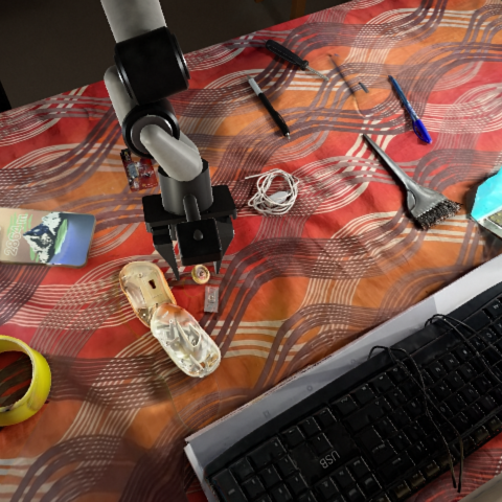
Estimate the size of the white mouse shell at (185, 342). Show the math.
Real span ≈ 10.1 cm
Edges: (156, 307), (211, 372)
Span in the image = √((211 - 156)² + (372 - 307)²) = 85 px
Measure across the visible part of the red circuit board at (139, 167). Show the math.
Real span ≈ 3.9 cm
Edges: (125, 172), (152, 164)
Span in the image = √((152 - 125)² + (172 - 164)²) = 28 px
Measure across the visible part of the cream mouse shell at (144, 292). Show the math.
Real span ≈ 5.1 cm
Edges: (129, 301), (166, 280)
Span in the image = √((166 - 129)² + (301 - 280)²) = 43 px
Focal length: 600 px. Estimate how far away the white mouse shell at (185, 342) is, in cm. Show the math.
Distance = focal length · real span / span in the image = 600 · 10.1 / 85 = 71.3 cm
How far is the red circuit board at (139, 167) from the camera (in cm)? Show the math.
Distance = focal length · real span / span in the image = 600 · 3.9 / 28 = 83.6 cm
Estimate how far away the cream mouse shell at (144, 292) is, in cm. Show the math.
Distance = focal length · real span / span in the image = 600 · 5.1 / 43 = 71.2 cm
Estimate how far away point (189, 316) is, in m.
0.72
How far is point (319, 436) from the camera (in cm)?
62.3
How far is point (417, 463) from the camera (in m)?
0.62
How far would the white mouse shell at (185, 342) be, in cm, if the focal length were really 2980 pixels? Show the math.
Distance = focal length · real span / span in the image = 2980 · 10.1 / 85 = 354.1 cm
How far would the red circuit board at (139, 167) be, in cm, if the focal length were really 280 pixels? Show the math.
Distance = focal length · real span / span in the image = 280 · 3.9 / 28 = 39.0 cm
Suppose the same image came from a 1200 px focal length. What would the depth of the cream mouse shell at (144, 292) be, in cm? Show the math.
Distance = focal length · real span / span in the image = 1200 · 5.1 / 43 = 142.3 cm
